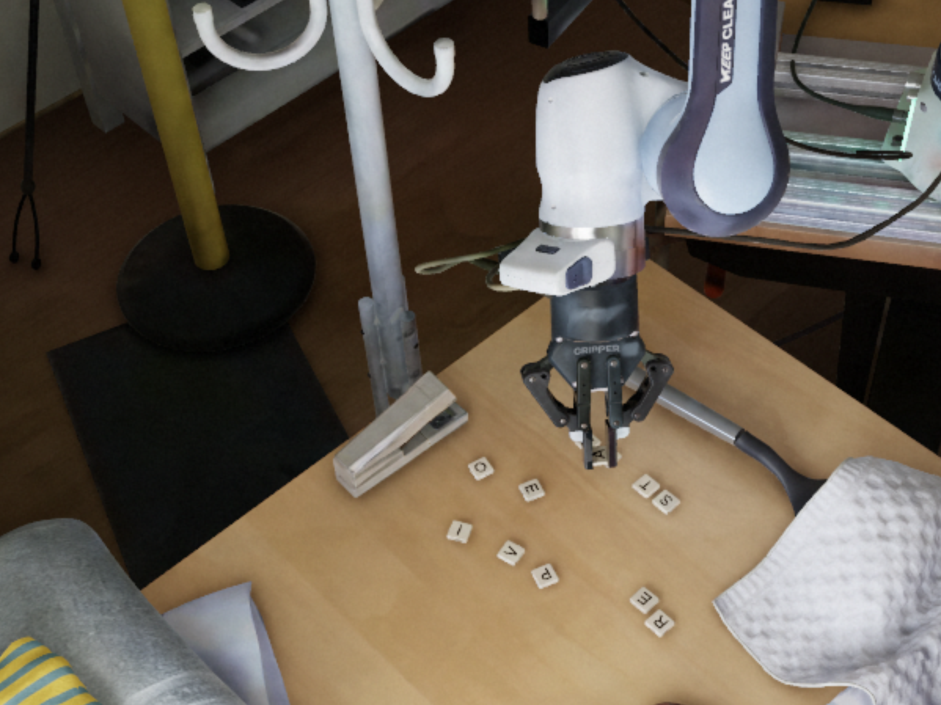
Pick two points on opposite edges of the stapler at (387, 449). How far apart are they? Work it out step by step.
True size ≈ 13.3 cm
Edge pixels: (344, 488), (452, 392)
Size in the image = sqrt((452 - 344)^2 + (488 - 392)^2) = 144 px
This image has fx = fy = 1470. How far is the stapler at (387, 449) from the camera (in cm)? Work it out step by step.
Distance from the camera = focal length * true size / size in the image = 1470 * 13.3 / 144 = 135.8 cm
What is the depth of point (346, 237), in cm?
264.5
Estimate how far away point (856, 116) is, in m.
1.68
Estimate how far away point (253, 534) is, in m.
1.34
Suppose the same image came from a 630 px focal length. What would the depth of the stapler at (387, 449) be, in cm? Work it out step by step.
Distance from the camera = focal length * true size / size in the image = 630 * 13.3 / 144 = 58.2 cm
